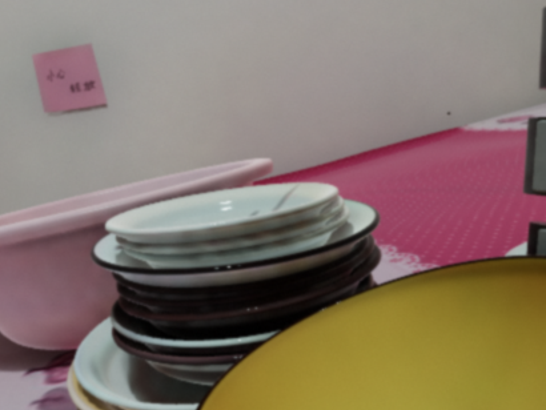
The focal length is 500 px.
Q: Compare the depth of the white plate near (x=223, y=214) and the pink note; which is closer to the camera?
A: the white plate
Q: Let me know whether the pink note exceeds 4 inches in width. Answer yes or no.
A: yes
Q: What depth would a depth sensor at the camera report for the dark brown plate near (x=192, y=293)?
A: 9.4 inches
